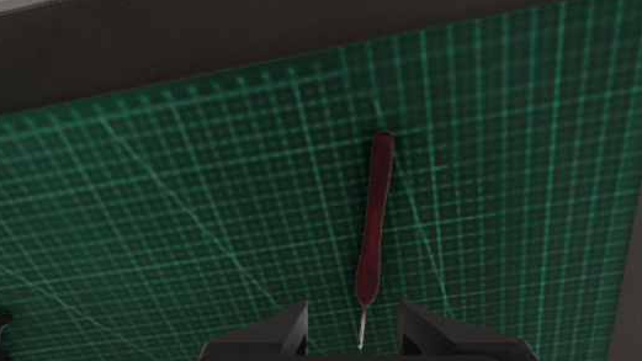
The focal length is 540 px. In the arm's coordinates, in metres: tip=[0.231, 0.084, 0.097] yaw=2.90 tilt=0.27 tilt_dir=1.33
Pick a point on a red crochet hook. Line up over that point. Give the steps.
Red crochet hook: pixel (365, 296)
Going straight down, the gripper lands at: (348, 218)
Error right in the picture ≈ 0.010 m
Error up in the picture ≈ -0.042 m
Picture right, in the arm's axes = (cos(yaw), sin(yaw)) = (cos(2.90), sin(2.90)) = (-0.971, 0.239)
Picture up, in the arm's axes = (-sin(yaw), cos(yaw)) = (-0.239, -0.971)
Move = error right × picture right + error up × picture up = 0.010 × (-0.971, 0.239) + (-0.042) × (-0.239, -0.971) = (0.000, 0.043) m
Target = tip + move = (0.231, 0.084) + (0.000, 0.043) = (0.231, 0.127) m
Length of the move = √(0.000² + 0.043²) = 0.043 m
Already lined up (within 0.02 m)? 0.043 ≥ 0.02, so no
